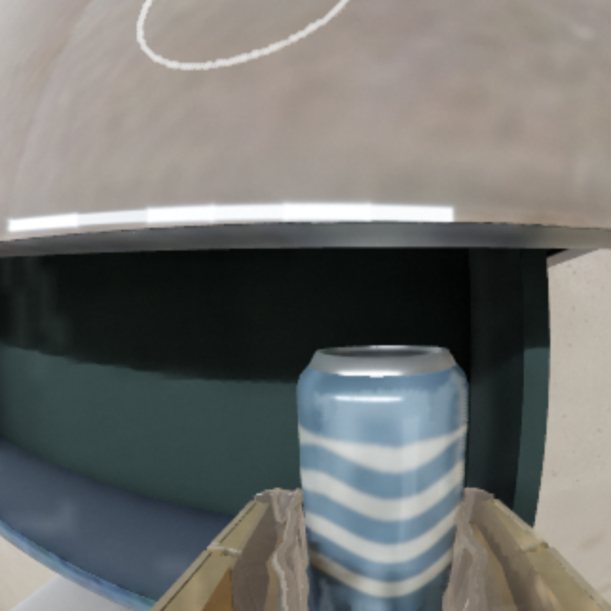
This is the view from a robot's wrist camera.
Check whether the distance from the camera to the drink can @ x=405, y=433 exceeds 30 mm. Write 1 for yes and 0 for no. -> 1
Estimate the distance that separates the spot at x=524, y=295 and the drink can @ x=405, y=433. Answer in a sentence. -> The Euclidean distance from the spot at x=524, y=295 to the drink can @ x=405, y=433 measures 8.8 cm.
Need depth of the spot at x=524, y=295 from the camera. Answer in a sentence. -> From the lens, the spot at x=524, y=295 is about 12.8 cm away.
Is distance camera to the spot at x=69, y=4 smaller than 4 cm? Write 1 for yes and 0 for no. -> 0
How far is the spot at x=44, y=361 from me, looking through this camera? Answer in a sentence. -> The estimated depth of the spot at x=44, y=361 from the camera is 28.6 cm.
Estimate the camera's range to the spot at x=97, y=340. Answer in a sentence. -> The spot at x=97, y=340 appears at a camera distance of 27.4 cm.
